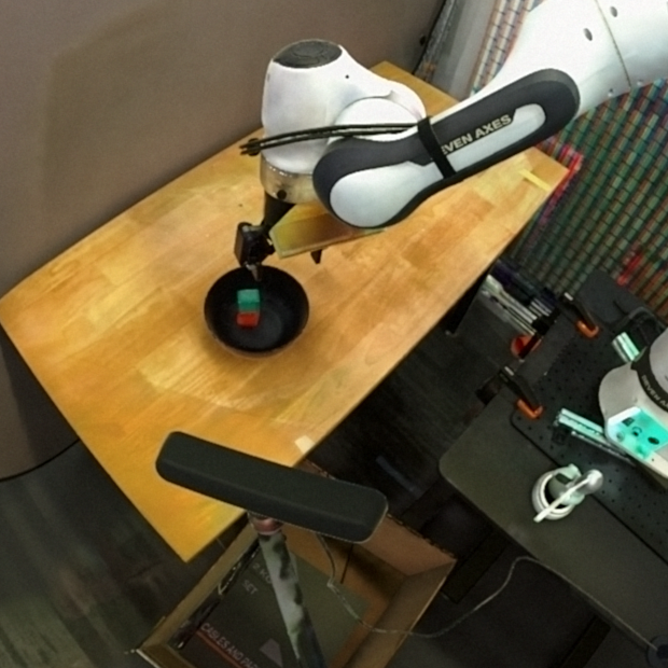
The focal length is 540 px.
- dist the open cardboard box seen at <156, 653> to the controller seen at <562, 487> (cm): 85.1
- point <240, 136> depth (cm): 118.3
- more distant: the controller seen at <562, 487> or point <363, 234>: controller seen at <562, 487>
- straight-line distance point <363, 234> to point <240, 136> (cm): 71.6
- distance camera to point <330, 13> (cm): 108.2
- more distant of point <178, 336> / point <202, 203>: point <202, 203>
- Distance (point <394, 252>, point <169, 58>) (cm): 56.1
- depth reading for the open cardboard box seen at <156, 653> (cm): 95.1
